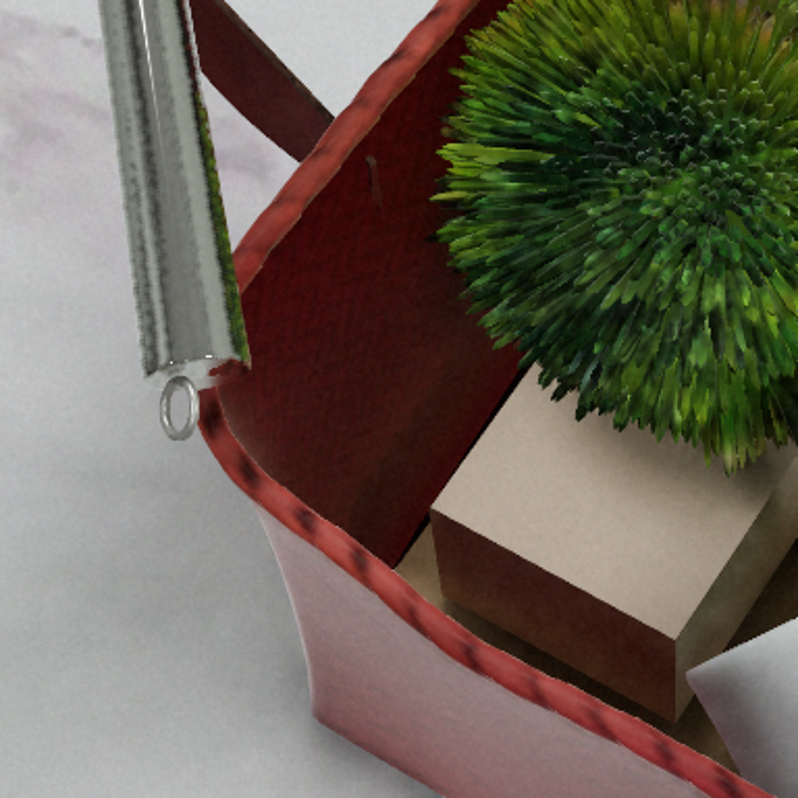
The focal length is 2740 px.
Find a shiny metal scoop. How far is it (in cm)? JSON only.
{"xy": [146, 104], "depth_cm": 52.1}
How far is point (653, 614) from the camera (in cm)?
59.8
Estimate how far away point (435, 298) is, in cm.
64.5
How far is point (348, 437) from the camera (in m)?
0.64
